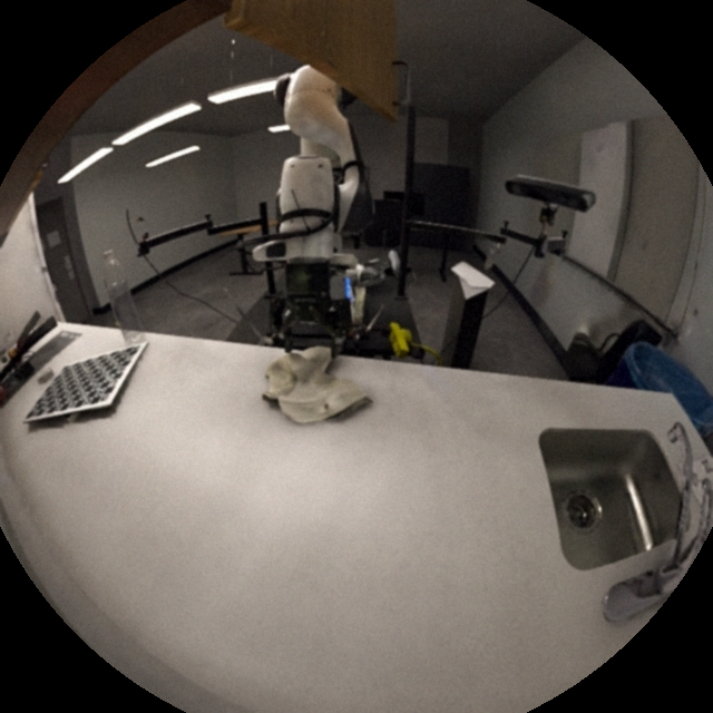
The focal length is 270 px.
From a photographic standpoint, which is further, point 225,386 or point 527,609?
point 225,386

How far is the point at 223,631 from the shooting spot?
15.8 centimetres

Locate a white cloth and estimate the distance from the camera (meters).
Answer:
(304, 378), 0.481 meters

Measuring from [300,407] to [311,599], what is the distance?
0.292 m

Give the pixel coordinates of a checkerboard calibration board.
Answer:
[101,389]

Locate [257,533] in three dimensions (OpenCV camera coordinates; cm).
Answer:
(-12.1, 21.7, 27.1)

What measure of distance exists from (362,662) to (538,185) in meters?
0.698

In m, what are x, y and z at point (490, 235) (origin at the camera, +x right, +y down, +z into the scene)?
(0.429, -0.386, 0.738)

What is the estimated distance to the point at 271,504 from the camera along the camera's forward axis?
307 millimetres

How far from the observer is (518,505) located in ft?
0.946

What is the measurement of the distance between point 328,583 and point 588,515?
569 mm

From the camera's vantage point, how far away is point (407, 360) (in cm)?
205.0

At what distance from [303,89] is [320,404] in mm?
609

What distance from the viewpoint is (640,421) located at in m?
0.365

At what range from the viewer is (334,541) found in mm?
269

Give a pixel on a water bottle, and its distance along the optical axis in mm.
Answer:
[111, 265], 504 mm

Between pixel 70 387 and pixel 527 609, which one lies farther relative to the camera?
pixel 70 387

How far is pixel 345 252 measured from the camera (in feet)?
5.394

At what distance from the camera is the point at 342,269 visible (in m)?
0.479

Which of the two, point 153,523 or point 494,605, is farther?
point 153,523
